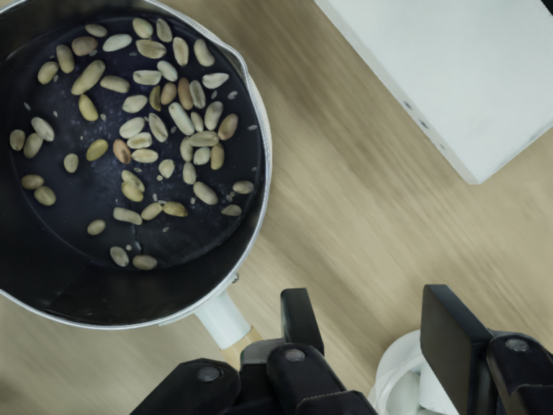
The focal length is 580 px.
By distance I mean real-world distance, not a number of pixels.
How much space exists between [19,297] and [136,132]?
0.366 ft

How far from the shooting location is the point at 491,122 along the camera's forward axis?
286 millimetres

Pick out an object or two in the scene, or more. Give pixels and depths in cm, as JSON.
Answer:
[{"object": "loose peanut", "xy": [122, 214], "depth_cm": 35.0}, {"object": "single peanut", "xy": [126, 157], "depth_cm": 34.0}]

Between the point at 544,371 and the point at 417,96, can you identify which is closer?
the point at 544,371

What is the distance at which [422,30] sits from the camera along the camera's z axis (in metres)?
0.276

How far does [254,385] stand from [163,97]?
24.2 centimetres

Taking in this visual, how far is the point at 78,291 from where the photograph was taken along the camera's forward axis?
0.320m

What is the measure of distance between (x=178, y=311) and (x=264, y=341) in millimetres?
157

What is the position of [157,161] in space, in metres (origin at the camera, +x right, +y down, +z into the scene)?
(-0.072, -0.027, 0.346)

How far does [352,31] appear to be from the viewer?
28.5cm

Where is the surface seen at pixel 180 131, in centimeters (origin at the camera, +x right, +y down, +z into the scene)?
(-5.7, -4.5, 34.2)

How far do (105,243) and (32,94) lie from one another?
9.8cm

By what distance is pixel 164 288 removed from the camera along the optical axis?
0.331 m

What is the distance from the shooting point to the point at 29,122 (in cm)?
34.2

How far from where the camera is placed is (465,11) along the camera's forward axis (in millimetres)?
273

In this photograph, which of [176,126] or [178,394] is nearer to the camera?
[178,394]

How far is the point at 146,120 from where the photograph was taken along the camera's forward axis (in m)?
0.339

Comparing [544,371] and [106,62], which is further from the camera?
[106,62]
